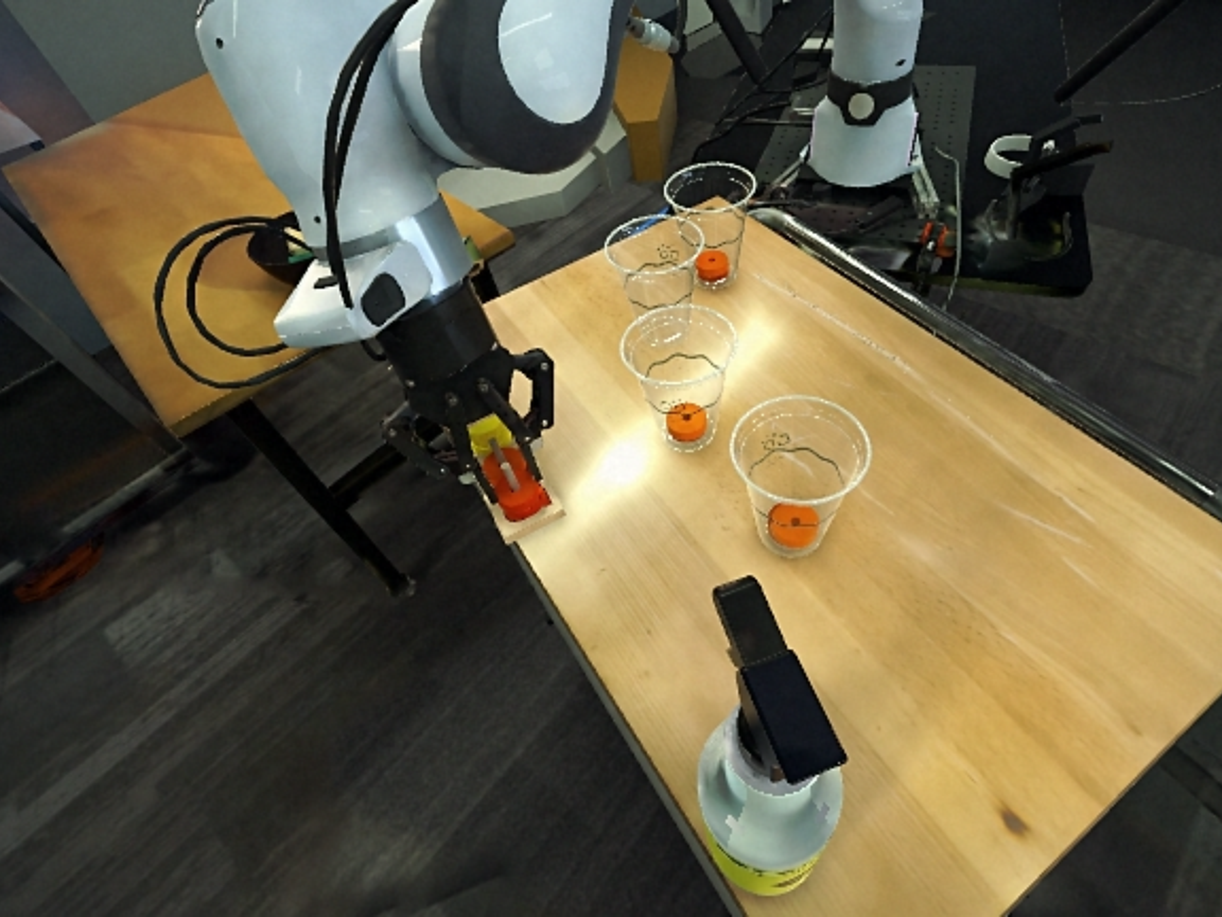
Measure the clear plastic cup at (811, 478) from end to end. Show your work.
Physical span ~ 9.8 cm
Edge pixels: (781, 397), (828, 525)
Span in pixels = sqrt((828 - 781)**2 + (525 - 397)**2) = 136 px
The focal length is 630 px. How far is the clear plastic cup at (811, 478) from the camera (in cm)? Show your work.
Depth = focal length * physical span / span in pixels = 630 * 9.8 / 136 = 45.4 cm
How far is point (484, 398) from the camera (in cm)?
46.9
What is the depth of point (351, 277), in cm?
36.6
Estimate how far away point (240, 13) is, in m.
0.308
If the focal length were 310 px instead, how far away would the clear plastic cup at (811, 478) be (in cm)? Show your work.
Depth = focal length * physical span / span in pixels = 310 * 9.8 / 136 = 22.3 cm
